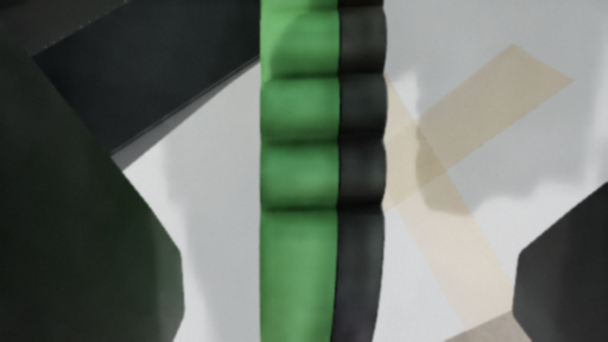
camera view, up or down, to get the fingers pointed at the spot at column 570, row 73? up
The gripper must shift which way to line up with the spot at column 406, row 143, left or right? right
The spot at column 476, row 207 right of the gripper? yes
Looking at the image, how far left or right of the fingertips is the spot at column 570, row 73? right by 0.082m
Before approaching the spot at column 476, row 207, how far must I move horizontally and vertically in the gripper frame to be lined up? right by 0.056m and down by 0.021m
